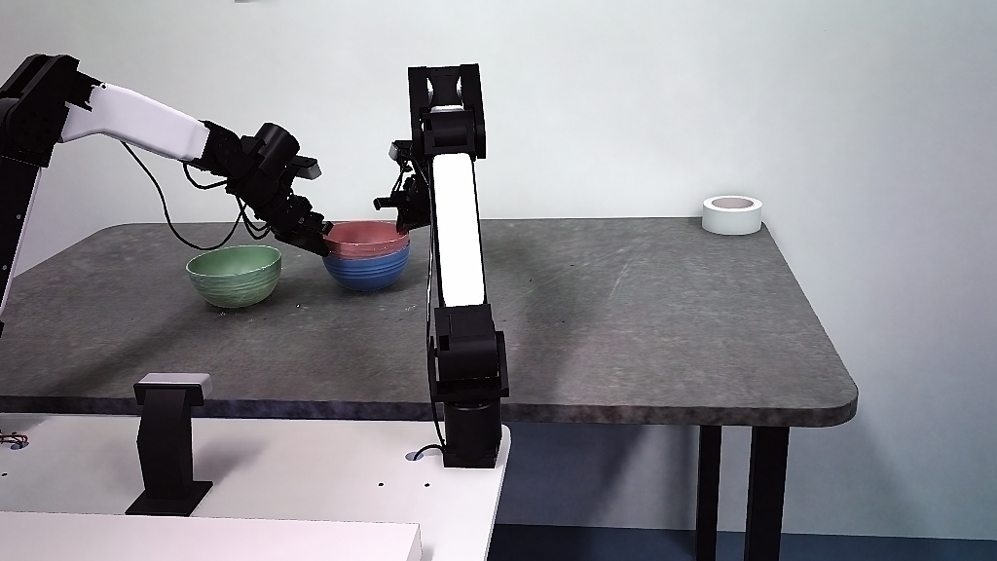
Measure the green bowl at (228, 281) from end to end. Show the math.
Actual span ≈ 13.5 cm
Edge pixels: (188, 277), (279, 277)
Span in pixels = 279 - 188 = 91 px
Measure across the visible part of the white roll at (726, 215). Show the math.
Actual span ≈ 10.5 cm
Edge pixels: (702, 215), (761, 215)
Span in pixels = 761 - 702 = 59 px
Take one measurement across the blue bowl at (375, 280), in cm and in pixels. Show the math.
Actual span ≈ 12.2 cm
Edge pixels: (332, 277), (406, 263)
Span in pixels = sqrt((406 - 332)^2 + (277 - 263)^2) = 75 px
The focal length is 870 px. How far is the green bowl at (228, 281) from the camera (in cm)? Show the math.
Distance = focal length * actual span / span in pixels = 870 * 13.5 / 91 = 129.1 cm
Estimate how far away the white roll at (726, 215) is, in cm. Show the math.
Distance = focal length * actual span / span in pixels = 870 * 10.5 / 59 = 154.8 cm
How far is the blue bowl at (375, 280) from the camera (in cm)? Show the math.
Distance = focal length * actual span / span in pixels = 870 * 12.2 / 75 = 141.5 cm
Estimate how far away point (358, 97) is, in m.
1.734
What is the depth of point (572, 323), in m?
1.272
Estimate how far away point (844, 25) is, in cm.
158.2
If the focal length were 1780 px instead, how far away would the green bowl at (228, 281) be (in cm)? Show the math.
Distance = focal length * actual span / span in pixels = 1780 * 13.5 / 91 = 264.1 cm
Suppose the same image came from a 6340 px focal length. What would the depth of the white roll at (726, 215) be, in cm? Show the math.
Distance = focal length * actual span / span in pixels = 6340 * 10.5 / 59 = 1128.3 cm
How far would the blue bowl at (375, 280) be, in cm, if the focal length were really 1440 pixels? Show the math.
Distance = focal length * actual span / span in pixels = 1440 * 12.2 / 75 = 234.2 cm
